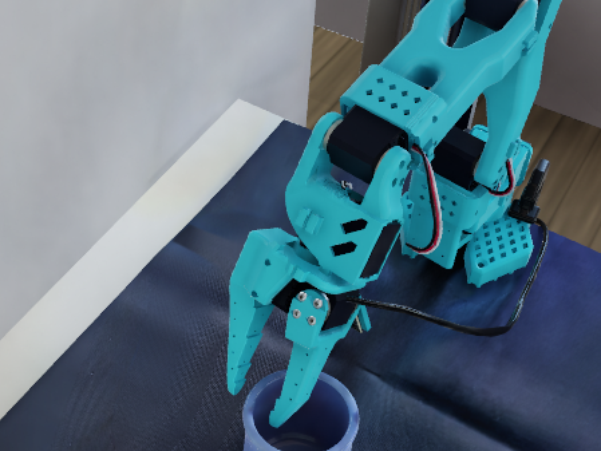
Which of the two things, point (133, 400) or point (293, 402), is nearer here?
point (293, 402)

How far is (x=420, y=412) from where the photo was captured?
659 millimetres

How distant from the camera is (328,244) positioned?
52.3 centimetres

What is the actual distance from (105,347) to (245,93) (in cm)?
32.4

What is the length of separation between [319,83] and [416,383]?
157.6cm

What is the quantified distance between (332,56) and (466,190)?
65.08 inches

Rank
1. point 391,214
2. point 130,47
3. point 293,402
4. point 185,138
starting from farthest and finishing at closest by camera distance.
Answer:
point 185,138 > point 130,47 > point 293,402 > point 391,214

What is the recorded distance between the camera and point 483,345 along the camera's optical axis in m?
0.71

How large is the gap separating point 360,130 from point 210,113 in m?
0.36

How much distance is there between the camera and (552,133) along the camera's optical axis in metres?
2.12

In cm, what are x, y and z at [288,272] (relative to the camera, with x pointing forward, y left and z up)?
(52.1, 0.6, -2.5)

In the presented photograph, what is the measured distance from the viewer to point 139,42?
708mm

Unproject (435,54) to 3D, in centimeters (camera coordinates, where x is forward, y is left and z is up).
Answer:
(55.0, -7.6, 9.6)

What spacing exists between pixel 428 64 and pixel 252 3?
34.2 centimetres

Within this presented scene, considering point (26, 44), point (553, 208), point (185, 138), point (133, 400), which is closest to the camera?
point (26, 44)

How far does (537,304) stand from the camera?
73.9cm

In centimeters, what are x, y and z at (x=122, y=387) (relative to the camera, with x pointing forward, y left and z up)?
(65.8, 12.1, -11.0)

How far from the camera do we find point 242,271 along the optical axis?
0.55 meters

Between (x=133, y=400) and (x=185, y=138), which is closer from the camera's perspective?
(x=133, y=400)

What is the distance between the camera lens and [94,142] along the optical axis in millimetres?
701

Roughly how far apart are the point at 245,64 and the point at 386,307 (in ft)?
1.34

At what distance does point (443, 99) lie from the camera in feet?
1.75

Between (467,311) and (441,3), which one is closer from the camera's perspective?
(441,3)
